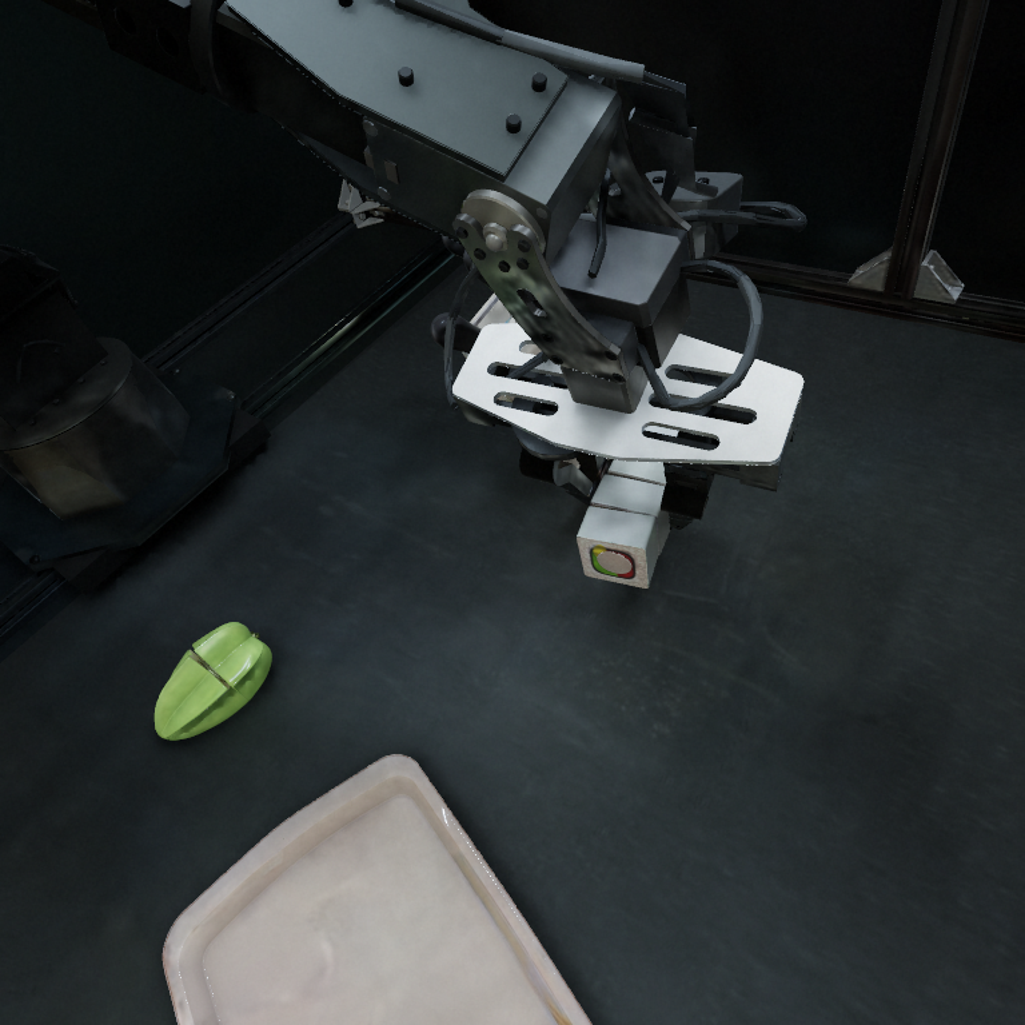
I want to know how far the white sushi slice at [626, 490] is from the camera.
I'd say 37.6 centimetres.
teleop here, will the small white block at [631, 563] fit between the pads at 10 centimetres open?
Yep.
